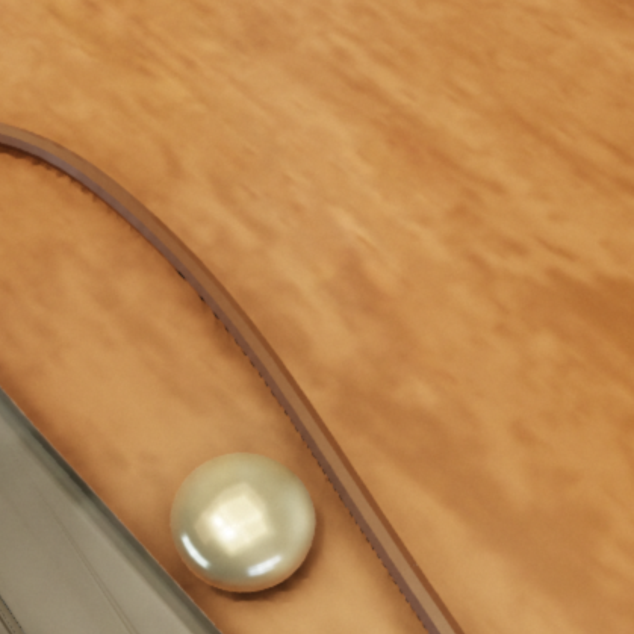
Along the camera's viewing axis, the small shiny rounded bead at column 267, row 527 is 13.4 cm out.
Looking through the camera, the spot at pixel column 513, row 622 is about 13.8 cm away.
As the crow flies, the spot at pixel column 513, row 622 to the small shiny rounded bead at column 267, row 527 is 3.1 cm.
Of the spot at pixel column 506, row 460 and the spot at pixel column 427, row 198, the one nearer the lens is the spot at pixel column 506, row 460.
